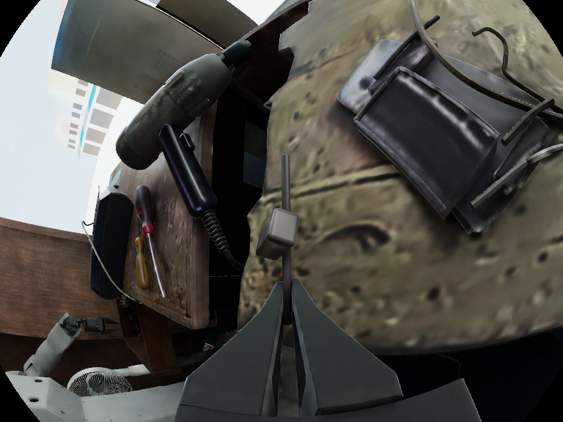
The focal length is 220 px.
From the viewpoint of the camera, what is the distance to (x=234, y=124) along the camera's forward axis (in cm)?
37.6

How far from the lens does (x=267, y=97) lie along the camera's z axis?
401 mm

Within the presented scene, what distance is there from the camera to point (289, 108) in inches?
7.40

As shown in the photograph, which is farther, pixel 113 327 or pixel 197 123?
pixel 113 327

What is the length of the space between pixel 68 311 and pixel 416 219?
49.53 inches

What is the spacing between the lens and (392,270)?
0.115 metres

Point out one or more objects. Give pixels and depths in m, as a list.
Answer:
- red handled screwdriver (142, 199): 0.328 m
- cable (447, 64): 0.084 m
- yellow handled screwdriver (144, 283): 0.295 m

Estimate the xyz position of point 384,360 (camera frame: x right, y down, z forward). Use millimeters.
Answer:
(411, 596, 675)

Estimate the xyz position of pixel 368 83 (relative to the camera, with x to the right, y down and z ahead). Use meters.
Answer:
(0.066, -0.097, 0.140)

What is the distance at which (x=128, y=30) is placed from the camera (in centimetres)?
24.7

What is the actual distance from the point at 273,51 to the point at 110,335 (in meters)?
1.296

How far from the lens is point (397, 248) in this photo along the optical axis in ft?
0.380

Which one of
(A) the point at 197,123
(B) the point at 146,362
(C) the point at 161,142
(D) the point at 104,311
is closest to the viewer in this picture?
(C) the point at 161,142

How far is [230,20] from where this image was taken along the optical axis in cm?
42.2

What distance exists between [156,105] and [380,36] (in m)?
0.265

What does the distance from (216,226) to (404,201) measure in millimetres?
175

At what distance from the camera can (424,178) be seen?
0.096 m

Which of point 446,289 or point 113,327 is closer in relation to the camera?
point 446,289
